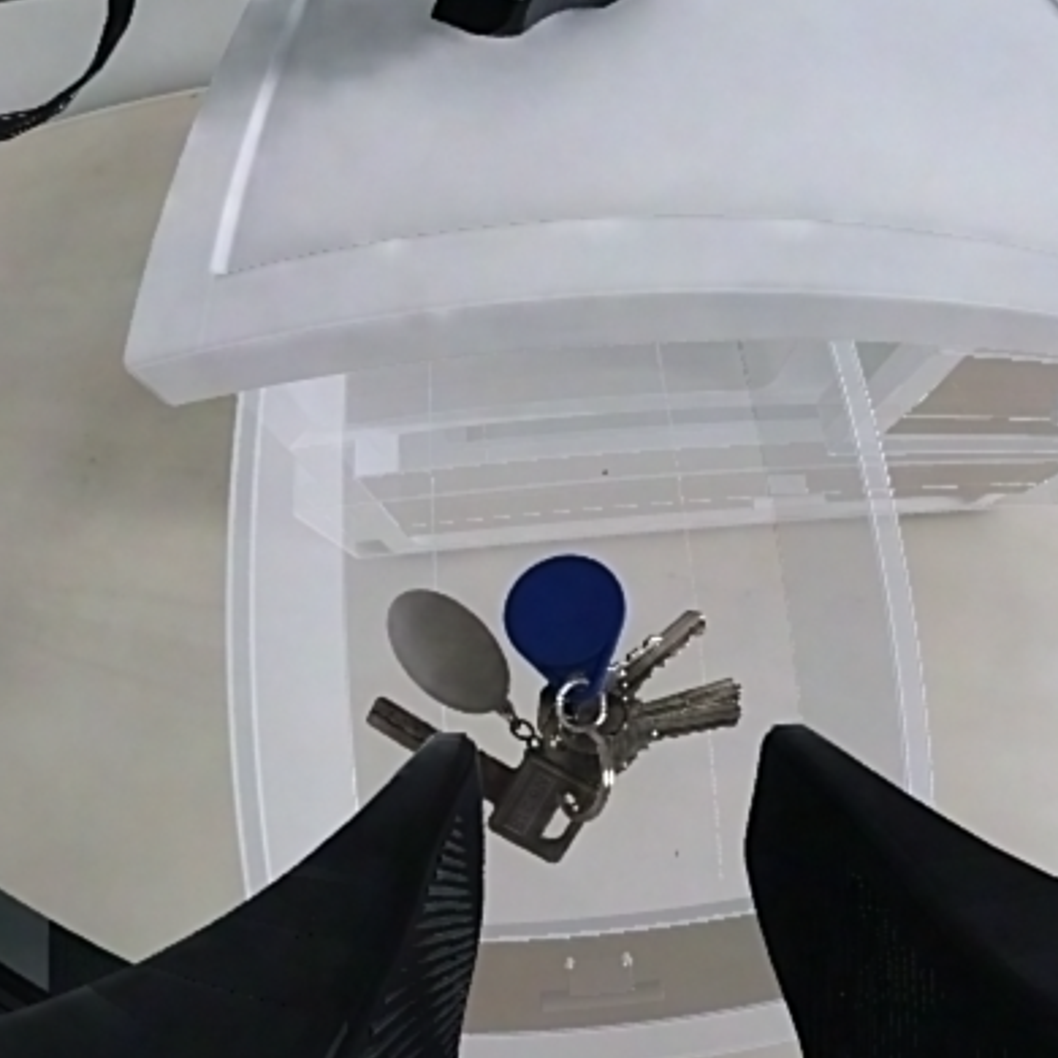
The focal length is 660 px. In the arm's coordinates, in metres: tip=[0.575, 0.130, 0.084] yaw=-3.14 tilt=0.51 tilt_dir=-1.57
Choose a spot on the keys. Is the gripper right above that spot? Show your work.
Keys: at (459, 655)
Going straight down, the gripper lands at: (594, 750)
Offset right in the picture ≈ -0.035 m
Offset up in the picture ≈ 0.025 m
Picture right, in the arm's axes = (cos(yaw), sin(yaw)) = (cos(-3.14), sin(-3.14)) = (-1.000, -0.002)
Picture up, in the arm's axes = (-sin(yaw), cos(yaw)) = (0.002, -1.000)
Move = offset right × picture right + offset up × picture up = -0.035 × (-1.000, -0.002) + 0.025 × (0.002, -1.000) = (0.035, -0.025) m
Goal = tip + move = (0.575, 0.130) + (0.035, -0.025) = (0.610, 0.105) m
Distance to move = √(0.035² + (-0.025)²) = 0.043 m
Lined up (within 0.02 m)? 0.043 ≥ 0.02, so no
